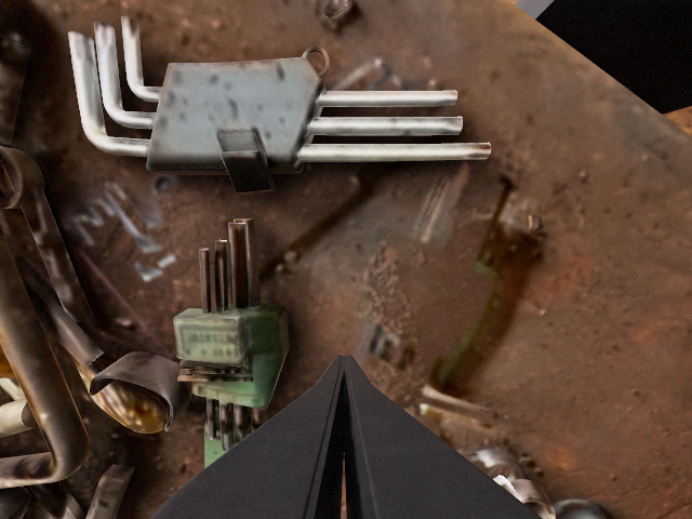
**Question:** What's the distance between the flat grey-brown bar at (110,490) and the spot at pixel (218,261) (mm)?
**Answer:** 147 millimeters

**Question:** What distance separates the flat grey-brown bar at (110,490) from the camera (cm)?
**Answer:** 15.3 centimeters

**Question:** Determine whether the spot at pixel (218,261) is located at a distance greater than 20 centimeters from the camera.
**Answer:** no

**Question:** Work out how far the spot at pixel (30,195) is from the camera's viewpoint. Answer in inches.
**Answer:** 5.1 inches

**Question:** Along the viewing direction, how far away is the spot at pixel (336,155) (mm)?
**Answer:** 117 millimeters

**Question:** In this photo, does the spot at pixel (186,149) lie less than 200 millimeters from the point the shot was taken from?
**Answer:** yes

